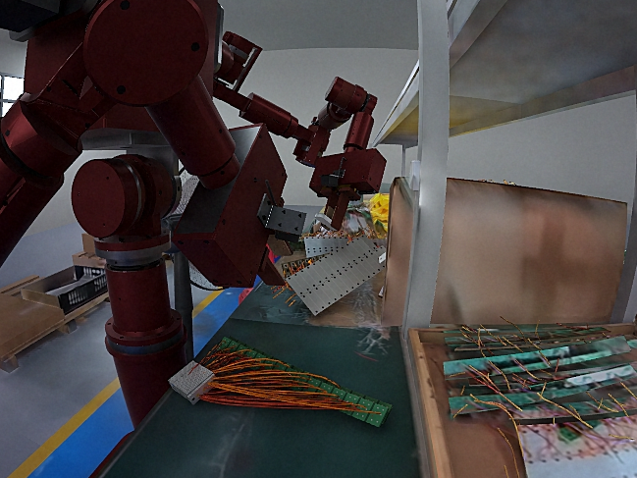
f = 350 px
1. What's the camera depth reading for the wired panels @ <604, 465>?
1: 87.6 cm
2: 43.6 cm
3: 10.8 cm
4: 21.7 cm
4: 21.7 cm
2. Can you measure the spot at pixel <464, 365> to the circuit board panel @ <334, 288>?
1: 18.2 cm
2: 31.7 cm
2: 31.7 cm
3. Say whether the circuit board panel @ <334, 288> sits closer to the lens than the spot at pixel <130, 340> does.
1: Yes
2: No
2: No
